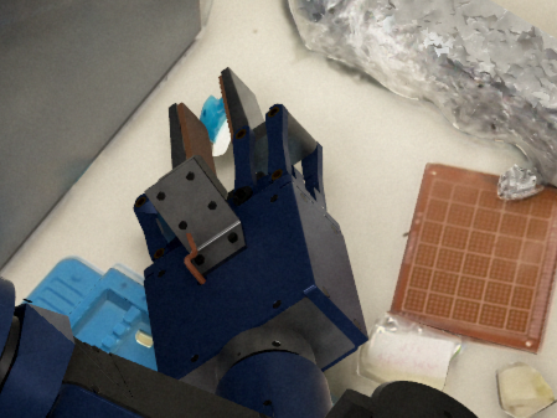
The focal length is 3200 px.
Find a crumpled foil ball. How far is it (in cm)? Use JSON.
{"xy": [526, 181], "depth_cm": 151.0}
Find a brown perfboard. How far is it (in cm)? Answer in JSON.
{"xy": [469, 235], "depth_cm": 150.7}
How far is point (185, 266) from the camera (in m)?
1.39
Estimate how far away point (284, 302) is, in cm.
132.7
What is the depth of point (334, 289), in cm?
134.1
